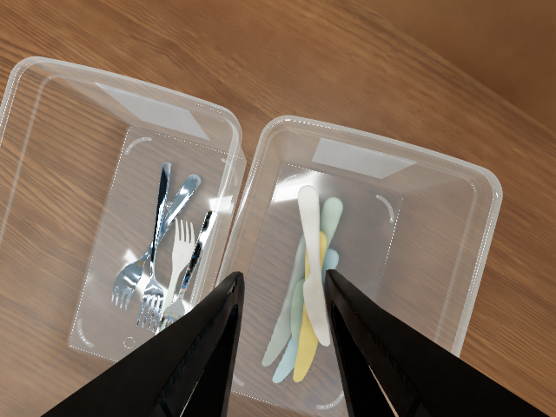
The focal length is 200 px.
Measured along the approach axis, the fingertips are short of the light grey knife @ column 279, row 342 by 3 inches.
To be aimed dead at point column 509, row 64, I should move in my camera view up.
The TCP must translate sideways to align with the white fork @ column 181, row 258, by 5 inches left.
The fingertips would draw even with the pale green knife @ column 333, row 204 after a forward move of 5 inches.
Between the white knife @ column 309, row 214 and the yellow knife @ column 308, row 348, the end-of-arm tool is nearest to the white knife.
Seen from the wrist camera, the light grey knife @ column 279, row 342 sits off the gripper axis vertically, at 7 inches down.
The silver fork @ column 128, row 277 sits 9 inches from the camera.
